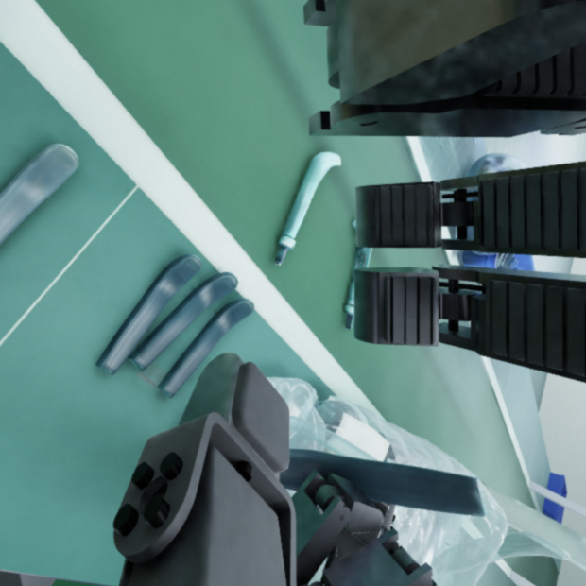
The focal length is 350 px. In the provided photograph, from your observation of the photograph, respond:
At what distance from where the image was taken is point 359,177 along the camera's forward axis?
0.572 meters

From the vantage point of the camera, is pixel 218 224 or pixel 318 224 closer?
pixel 218 224

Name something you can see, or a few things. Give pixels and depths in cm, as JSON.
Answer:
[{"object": "dark blue cover", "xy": [178, 269], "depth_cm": 31.5}]

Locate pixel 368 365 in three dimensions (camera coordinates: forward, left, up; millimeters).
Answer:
(717, -121, -116)

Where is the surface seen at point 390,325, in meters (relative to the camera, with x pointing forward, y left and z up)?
(0.120, -0.027, -0.007)

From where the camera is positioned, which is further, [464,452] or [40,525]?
[464,452]

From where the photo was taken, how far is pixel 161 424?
0.365 metres

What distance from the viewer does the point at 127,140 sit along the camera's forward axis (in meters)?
0.260

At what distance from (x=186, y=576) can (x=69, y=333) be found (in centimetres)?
27.2

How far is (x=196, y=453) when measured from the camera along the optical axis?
6.7cm

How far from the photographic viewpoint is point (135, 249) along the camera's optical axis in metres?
0.293

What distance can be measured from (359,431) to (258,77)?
0.456 metres

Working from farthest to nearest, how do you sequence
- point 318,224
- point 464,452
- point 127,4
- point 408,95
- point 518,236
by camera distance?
1. point 464,452
2. point 318,224
3. point 127,4
4. point 518,236
5. point 408,95

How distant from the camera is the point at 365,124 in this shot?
0.060 metres

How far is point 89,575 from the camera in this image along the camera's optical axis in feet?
1.123

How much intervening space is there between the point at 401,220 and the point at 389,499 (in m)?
0.205

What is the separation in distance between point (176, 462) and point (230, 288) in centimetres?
30.8

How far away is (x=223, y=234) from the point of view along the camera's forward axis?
1.212ft
